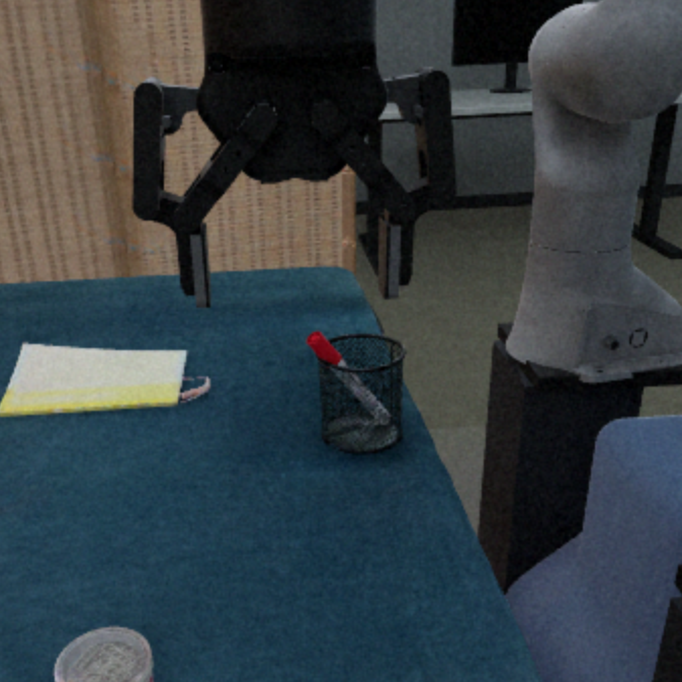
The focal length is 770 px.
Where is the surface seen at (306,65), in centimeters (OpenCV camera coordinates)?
(-1.5, -11.7, 33.6)

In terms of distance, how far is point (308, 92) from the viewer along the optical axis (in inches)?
13.39

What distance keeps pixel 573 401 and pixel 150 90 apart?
723 mm

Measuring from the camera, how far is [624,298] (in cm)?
90.3

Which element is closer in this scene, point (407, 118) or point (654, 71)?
point (407, 118)

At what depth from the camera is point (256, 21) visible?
1.001ft

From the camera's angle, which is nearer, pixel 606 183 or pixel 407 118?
pixel 407 118

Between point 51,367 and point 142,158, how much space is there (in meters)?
0.68

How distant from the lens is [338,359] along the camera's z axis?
76.4 cm

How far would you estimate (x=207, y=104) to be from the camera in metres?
0.34

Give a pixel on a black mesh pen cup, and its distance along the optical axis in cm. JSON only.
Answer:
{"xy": [385, 438], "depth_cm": 80.3}

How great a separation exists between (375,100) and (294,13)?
5.7 centimetres

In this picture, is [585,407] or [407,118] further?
[585,407]

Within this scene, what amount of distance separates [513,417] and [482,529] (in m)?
0.25

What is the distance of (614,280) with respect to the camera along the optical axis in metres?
0.90

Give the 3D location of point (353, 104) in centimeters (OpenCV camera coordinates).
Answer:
(0.5, -10.3, 34.4)

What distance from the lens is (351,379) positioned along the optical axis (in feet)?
2.56

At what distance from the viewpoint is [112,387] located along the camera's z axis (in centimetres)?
91.3
